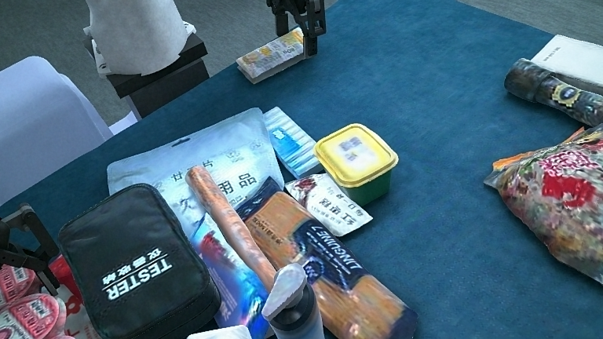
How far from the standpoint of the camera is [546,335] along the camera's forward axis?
0.505 meters

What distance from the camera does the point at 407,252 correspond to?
0.597 m

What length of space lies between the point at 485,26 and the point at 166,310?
2.106ft

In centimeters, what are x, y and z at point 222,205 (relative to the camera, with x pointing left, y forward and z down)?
(9.4, 64.8, 4.3)

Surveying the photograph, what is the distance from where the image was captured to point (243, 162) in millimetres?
725

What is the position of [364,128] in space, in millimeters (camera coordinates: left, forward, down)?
(-77, 662, -50)

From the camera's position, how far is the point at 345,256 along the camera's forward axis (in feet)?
1.908

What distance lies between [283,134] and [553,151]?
1.112 ft

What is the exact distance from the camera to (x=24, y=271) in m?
0.592

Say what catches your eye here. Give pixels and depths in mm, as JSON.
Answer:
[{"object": "brown stick", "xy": [225, 219], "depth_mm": 633}, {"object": "yellow lidded container", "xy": [370, 161], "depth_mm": 626}, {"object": "dark cylindrical container", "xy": [560, 91], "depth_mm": 674}, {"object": "black zip case", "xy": [143, 285], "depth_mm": 556}, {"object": "pump bottle", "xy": [298, 299], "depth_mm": 445}]

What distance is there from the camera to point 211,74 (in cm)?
228.0

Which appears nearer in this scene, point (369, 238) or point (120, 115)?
point (369, 238)

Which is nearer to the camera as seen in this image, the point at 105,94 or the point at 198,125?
the point at 198,125

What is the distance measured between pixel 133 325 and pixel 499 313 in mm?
354

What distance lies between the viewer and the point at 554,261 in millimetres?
555

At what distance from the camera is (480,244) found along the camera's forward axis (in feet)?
1.922

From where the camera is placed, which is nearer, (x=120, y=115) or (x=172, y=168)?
(x=172, y=168)

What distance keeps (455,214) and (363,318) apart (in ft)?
0.566
